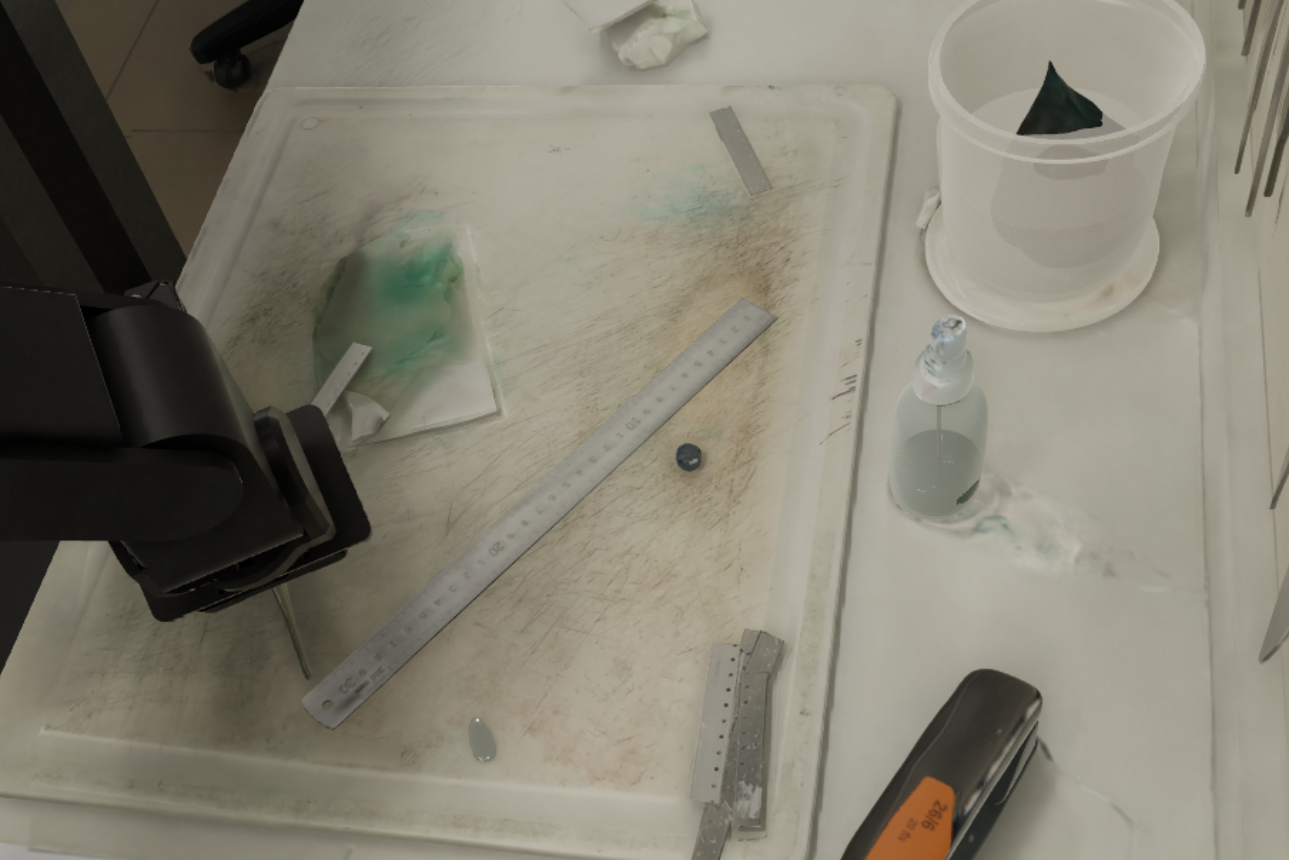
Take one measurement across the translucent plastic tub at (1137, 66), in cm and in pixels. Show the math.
True size ≈ 12.2 cm
Opposite edges: (928, 86), (1162, 173)
Size in the image = √((1162 - 928)² + (173 - 86)²) = 250 px
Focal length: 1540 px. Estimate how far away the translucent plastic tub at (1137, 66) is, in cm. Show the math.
Depth = focal length · true size / size in the image = 1540 · 12.2 / 250 = 75.2 cm
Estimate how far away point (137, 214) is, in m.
1.129
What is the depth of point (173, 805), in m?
0.711
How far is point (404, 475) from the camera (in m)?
0.800
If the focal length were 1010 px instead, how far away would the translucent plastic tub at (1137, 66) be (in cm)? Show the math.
Depth = focal length · true size / size in the image = 1010 · 12.2 / 250 = 49.3 cm
